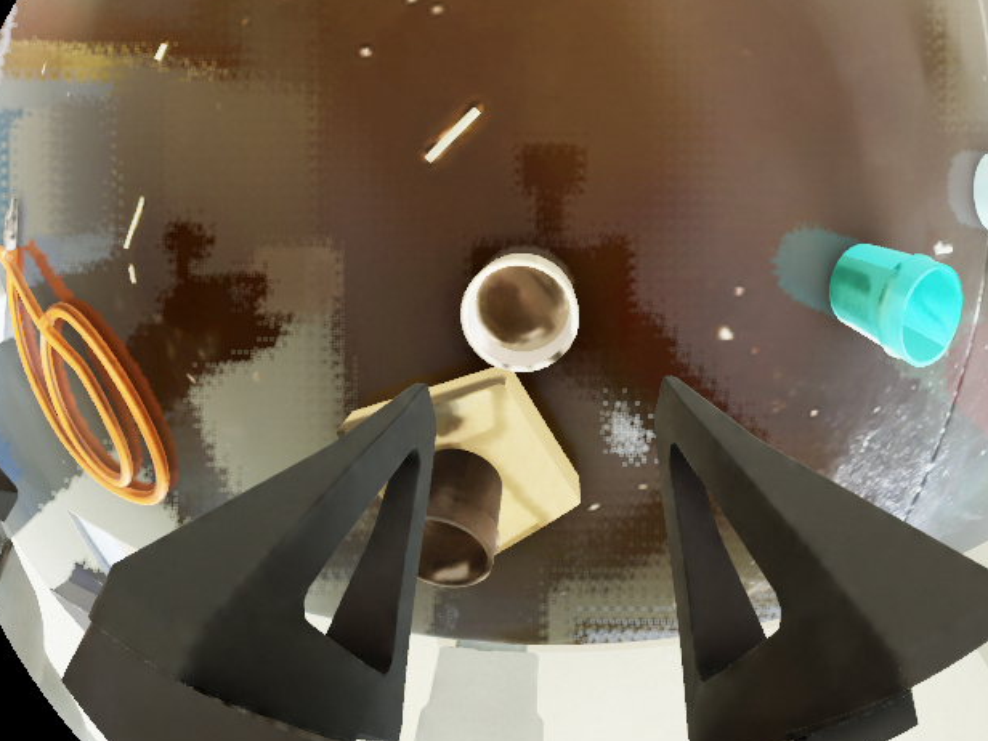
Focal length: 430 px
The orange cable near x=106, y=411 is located twenty-six centimetres from the end effector's fingertips.
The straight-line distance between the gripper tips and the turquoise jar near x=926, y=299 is fourteen centimetres.
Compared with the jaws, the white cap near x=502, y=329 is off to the left.
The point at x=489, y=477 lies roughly five centimetres from the fingertips.
